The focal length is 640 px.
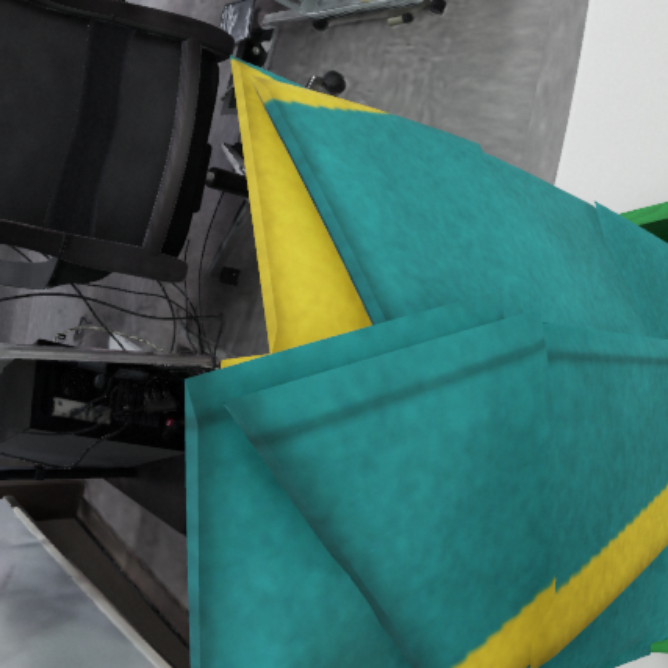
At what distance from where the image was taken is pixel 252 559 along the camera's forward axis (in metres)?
0.084

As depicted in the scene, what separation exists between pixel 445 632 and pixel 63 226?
1.062 m

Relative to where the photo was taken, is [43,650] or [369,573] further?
[43,650]

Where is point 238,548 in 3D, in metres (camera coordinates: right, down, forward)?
(-0.013, 0.029, 0.084)

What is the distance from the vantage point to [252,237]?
1771mm

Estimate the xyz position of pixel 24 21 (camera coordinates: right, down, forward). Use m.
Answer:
(-0.482, -0.525, 0.878)

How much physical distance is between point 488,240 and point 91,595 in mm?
1684

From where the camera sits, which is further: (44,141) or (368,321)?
(44,141)

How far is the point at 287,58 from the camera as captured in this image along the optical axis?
5.711 feet

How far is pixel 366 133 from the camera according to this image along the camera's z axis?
0.157 meters

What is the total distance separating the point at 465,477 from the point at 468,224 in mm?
81

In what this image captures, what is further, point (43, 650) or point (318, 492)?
point (43, 650)

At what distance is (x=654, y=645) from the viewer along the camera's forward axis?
0.247m

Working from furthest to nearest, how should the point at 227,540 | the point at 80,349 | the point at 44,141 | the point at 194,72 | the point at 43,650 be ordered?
the point at 80,349, the point at 43,650, the point at 194,72, the point at 44,141, the point at 227,540

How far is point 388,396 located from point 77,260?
3.441ft

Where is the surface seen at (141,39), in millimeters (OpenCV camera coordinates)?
(-330, -537, 1041)

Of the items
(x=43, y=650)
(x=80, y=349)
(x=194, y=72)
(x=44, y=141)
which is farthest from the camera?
(x=80, y=349)

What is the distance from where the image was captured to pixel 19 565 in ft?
5.311

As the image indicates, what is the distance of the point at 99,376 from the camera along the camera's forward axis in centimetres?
154.2

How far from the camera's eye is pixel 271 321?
123 millimetres

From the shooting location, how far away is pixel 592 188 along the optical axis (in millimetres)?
336

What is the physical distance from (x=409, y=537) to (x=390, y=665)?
25 millimetres

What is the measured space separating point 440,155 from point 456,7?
1397 millimetres
